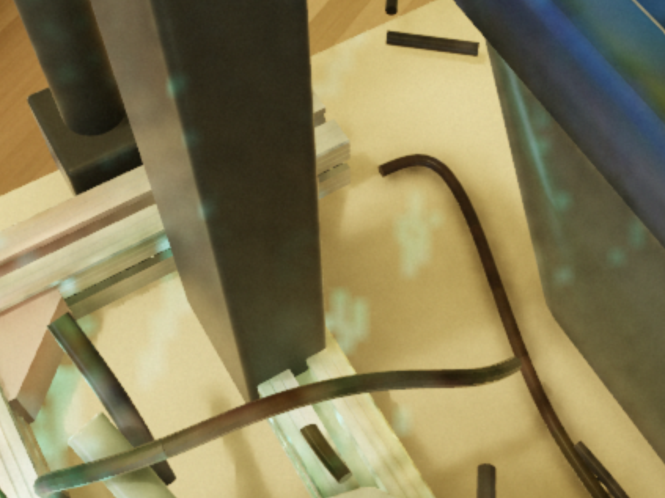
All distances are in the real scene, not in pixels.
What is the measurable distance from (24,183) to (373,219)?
1076 mm

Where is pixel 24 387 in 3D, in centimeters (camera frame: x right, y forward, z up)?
(-12.8, 42.2, -5.8)

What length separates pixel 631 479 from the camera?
42.7 centimetres

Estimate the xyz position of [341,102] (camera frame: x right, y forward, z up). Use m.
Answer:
(0.005, 0.530, 0.078)

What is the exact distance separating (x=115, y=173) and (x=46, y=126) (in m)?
0.038

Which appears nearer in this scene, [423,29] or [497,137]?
[497,137]

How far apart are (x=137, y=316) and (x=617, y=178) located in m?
0.283

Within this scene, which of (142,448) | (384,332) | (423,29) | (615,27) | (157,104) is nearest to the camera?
(615,27)

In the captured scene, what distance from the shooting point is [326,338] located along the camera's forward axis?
1.353 feet

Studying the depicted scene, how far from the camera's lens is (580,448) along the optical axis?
424 mm

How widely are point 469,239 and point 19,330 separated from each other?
0.212 meters

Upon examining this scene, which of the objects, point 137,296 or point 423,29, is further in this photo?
point 423,29

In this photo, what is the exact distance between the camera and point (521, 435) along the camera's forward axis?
0.438 metres

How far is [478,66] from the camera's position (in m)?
0.540

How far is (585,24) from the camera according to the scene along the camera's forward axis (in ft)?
0.770

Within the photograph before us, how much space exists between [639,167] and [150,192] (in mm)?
276

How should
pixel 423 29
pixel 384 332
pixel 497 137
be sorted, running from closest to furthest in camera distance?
pixel 384 332, pixel 497 137, pixel 423 29

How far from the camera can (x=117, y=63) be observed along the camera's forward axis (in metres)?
0.310

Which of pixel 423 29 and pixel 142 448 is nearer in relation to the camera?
pixel 142 448

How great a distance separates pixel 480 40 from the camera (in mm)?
549

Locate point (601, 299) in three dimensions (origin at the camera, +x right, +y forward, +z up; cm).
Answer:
(9.7, 35.5, -1.8)

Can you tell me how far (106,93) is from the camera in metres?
0.447

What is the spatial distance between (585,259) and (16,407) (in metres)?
0.242
